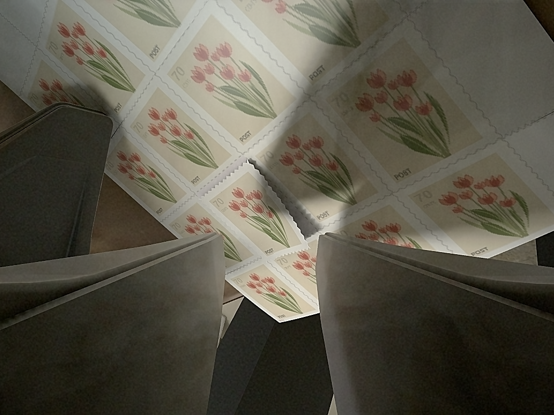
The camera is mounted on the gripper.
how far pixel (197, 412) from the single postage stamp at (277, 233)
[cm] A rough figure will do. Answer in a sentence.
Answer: Between pixel (197, 412) and the single postage stamp at (277, 233), the distance is 5 centimetres.
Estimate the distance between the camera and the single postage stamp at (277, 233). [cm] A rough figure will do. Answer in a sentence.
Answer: The single postage stamp at (277, 233) is at a depth of 11 centimetres.
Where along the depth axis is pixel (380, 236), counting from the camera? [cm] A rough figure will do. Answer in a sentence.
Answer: Along the camera's viewing axis, pixel (380, 236) is 10 centimetres out.
